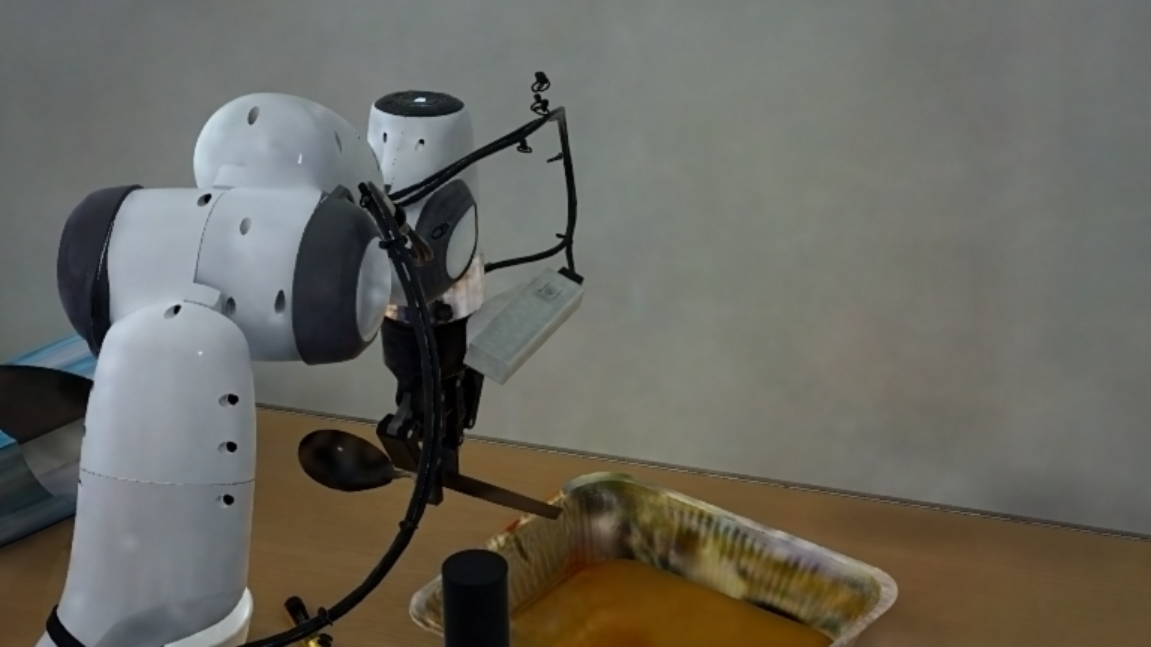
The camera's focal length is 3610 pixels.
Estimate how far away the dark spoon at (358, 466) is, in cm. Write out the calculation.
Real size ≈ 8.4 cm
Edges: (298, 446), (395, 479)
Size in pixels = √((395 − 298)² + (479 − 446)²) = 102 px
Depth = focal length × real size ÷ size in pixels = 3610 × 8.4 ÷ 102 = 297.3 cm
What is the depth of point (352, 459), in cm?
297.2
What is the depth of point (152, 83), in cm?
318.2
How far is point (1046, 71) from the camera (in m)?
2.90
